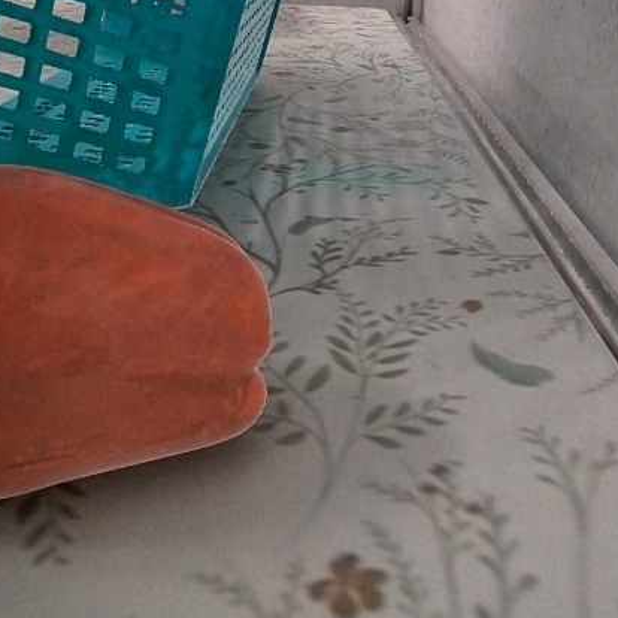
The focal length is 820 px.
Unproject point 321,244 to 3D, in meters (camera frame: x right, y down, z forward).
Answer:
(0.005, -0.024, 0.300)

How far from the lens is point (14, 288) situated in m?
0.143

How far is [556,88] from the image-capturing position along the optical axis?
46.5 cm

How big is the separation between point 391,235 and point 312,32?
51.8 cm

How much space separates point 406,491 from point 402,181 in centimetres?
22.0

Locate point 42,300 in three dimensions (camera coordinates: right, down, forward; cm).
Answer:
(-4.4, -0.1, 14.4)

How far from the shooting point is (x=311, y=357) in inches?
8.87

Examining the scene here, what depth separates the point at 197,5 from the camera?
0.857 feet

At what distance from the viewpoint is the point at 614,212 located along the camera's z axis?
1.206 ft

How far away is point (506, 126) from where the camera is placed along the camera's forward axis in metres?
0.566

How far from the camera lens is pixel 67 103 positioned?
270 mm

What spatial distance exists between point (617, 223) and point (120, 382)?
0.277m

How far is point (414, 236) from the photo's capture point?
30.8 cm
